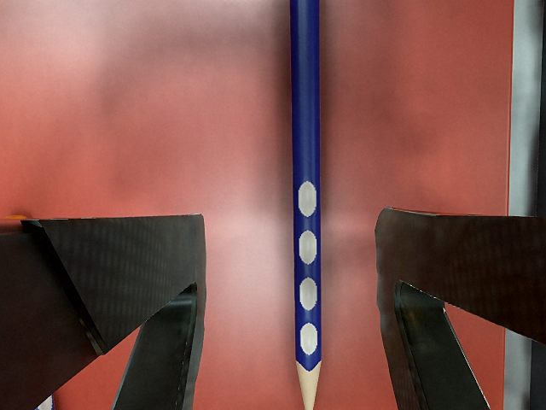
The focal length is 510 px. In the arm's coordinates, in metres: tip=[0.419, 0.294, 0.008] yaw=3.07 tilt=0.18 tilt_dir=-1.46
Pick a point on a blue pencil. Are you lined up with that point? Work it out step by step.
Blue pencil: pixel (309, 91)
Where the gripper would land: (284, 188)
Gap right in the picture ≈ 0.005 m
Gap up in the picture ≈ 0.026 m
Picture right, in the arm's axes = (cos(yaw), sin(yaw)) = (cos(3.07), sin(3.07)) = (-0.997, 0.072)
Picture up, in the arm's axes = (-sin(yaw), cos(yaw)) = (-0.072, -0.997)
Move = gap right × picture right + gap up × picture up = 0.005 × (-0.997, 0.072) + 0.026 × (-0.072, -0.997) = (-0.007, -0.026) m
Target = tip + move = (0.419, 0.294) + (-0.007, -0.026) = (0.412, 0.268) m
Distance to move = √((-0.007)² + (-0.026)²) = 0.027 m
Lined up (within 0.02 m)? 0.027 ≥ 0.02, so no
